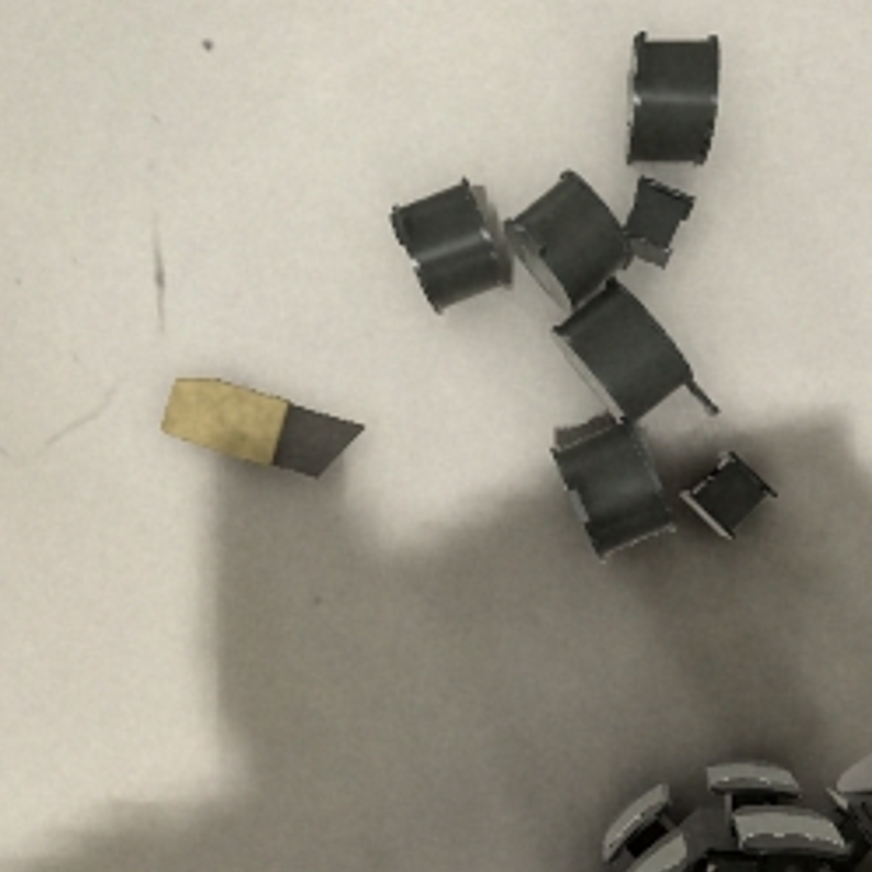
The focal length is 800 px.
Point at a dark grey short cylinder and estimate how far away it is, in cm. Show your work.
Position in the image: (677, 99)
Edges: (627, 99), (717, 103)
Apparent size = sqrt((717 - 627)**2 + (103 - 99)**2) = 90 px
True size ~ 2.2 cm
Distance from the camera = focal length * true size / apparent size = 800 * 2.2 / 90 = 19.6 cm
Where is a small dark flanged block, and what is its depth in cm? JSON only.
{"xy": [723, 485], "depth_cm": 20.5}
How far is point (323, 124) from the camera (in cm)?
23.2
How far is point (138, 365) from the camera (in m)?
0.23
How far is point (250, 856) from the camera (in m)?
0.22
